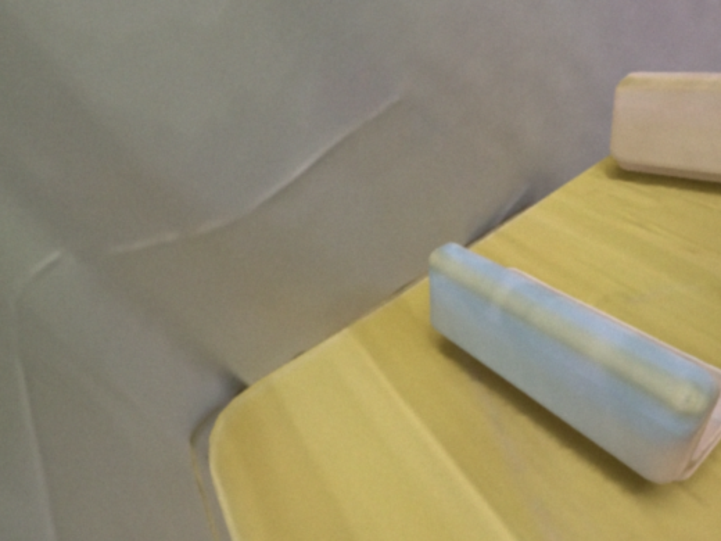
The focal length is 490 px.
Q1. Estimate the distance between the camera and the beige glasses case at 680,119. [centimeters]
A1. 35.2

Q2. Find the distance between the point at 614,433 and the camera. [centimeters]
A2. 22.8

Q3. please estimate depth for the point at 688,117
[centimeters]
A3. 34.8

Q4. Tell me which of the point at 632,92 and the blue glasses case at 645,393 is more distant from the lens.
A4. point at 632,92

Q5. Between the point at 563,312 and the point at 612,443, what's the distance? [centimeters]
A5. 6.5

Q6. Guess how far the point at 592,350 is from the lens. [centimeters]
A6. 22.1

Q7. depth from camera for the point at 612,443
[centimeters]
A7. 23.2

